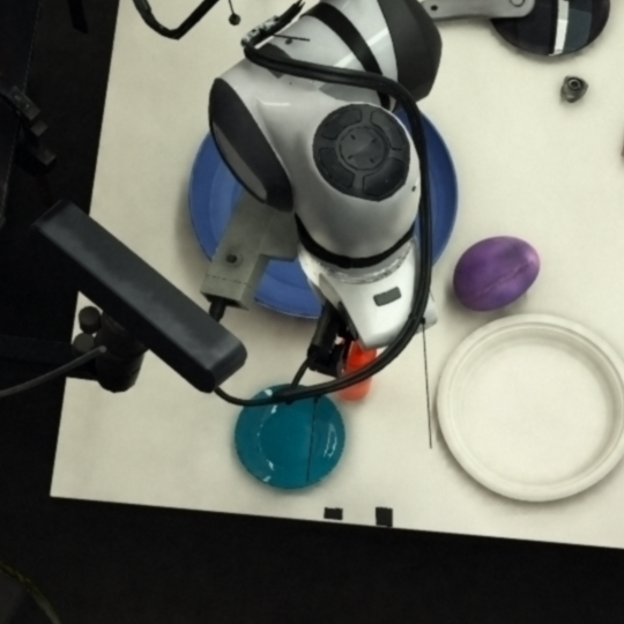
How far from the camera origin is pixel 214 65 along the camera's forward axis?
1.965m

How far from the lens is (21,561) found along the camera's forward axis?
8.422 feet

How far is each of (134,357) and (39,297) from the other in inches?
50.03

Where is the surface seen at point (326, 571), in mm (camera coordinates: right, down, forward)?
(18, 330, 2562)

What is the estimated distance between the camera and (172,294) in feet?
4.563

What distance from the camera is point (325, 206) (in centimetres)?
141.1

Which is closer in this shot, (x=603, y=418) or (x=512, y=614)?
(x=603, y=418)

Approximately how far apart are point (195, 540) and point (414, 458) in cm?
81.9

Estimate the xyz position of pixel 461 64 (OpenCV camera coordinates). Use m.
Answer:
(0.146, -0.241, 1.966)

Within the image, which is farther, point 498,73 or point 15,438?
point 15,438

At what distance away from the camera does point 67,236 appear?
1395mm

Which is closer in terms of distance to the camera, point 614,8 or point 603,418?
point 603,418

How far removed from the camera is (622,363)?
1828 mm

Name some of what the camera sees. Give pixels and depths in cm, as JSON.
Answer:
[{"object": "black frying pan", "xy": [524, 4], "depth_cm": 196.7}, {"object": "purple fruit", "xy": [481, 274], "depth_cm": 181.6}, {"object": "white plate", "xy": [498, 398], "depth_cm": 183.1}]

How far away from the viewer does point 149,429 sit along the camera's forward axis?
1821mm

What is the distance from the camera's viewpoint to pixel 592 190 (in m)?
1.914

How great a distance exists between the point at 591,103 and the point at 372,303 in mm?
530

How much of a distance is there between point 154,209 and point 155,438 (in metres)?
0.228
